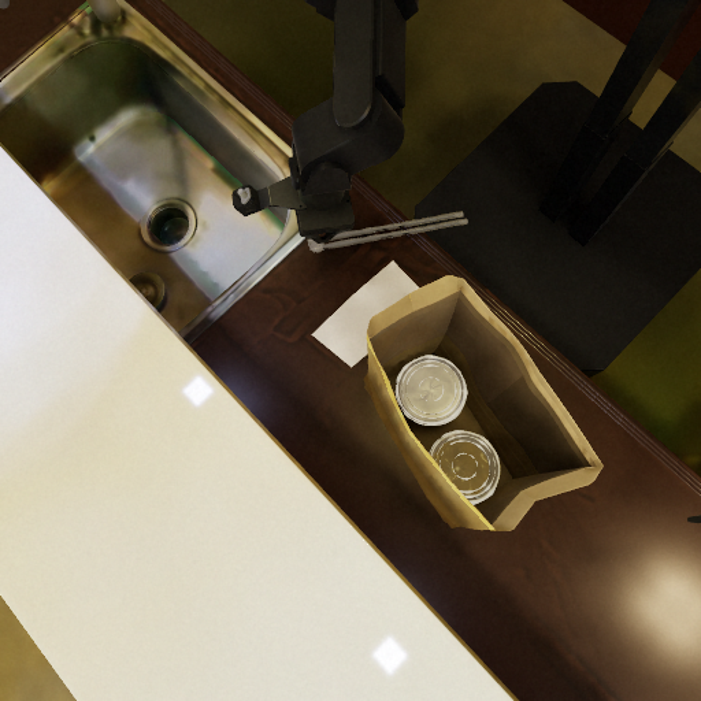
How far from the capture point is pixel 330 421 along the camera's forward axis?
0.791 metres

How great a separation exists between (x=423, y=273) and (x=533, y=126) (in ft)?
2.798

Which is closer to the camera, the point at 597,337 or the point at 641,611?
the point at 641,611

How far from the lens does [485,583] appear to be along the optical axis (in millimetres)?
728

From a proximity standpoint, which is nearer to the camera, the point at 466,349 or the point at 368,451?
the point at 466,349

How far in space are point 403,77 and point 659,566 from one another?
670 millimetres

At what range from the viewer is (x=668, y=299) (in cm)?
131.7

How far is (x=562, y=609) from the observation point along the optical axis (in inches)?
28.08

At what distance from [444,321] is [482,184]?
910 millimetres

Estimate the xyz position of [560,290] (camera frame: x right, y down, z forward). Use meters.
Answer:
(0.505, -0.143, 1.343)

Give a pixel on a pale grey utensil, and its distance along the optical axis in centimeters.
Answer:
(312,247), 84.0 centimeters

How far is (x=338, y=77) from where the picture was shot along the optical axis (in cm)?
55.3

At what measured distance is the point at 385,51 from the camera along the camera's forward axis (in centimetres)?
55.1

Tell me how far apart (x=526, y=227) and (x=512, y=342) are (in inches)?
36.67

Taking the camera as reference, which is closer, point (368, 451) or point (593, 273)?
point (368, 451)

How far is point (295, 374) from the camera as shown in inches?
31.87

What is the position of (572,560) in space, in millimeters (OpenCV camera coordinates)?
(289, 273, 725)

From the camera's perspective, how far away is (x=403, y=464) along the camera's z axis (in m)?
0.769
